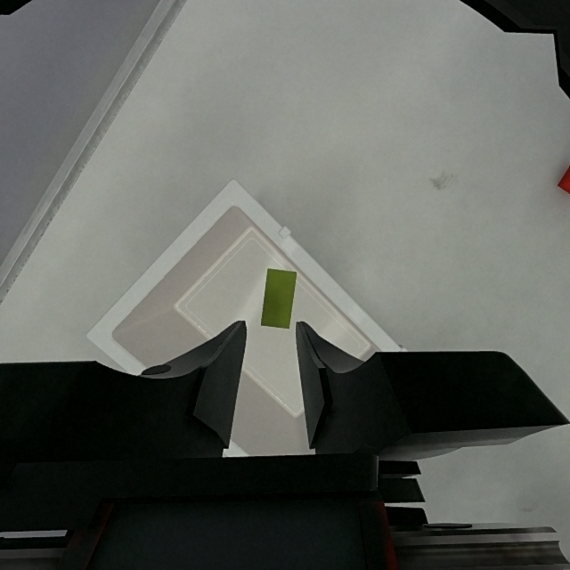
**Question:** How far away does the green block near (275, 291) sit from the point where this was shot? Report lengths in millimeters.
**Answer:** 190

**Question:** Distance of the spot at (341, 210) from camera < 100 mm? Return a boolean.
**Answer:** false

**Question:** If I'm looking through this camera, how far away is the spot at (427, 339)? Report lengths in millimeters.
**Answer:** 216

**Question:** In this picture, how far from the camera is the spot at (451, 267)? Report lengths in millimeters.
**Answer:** 209

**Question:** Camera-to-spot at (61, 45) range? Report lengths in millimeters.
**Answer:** 193

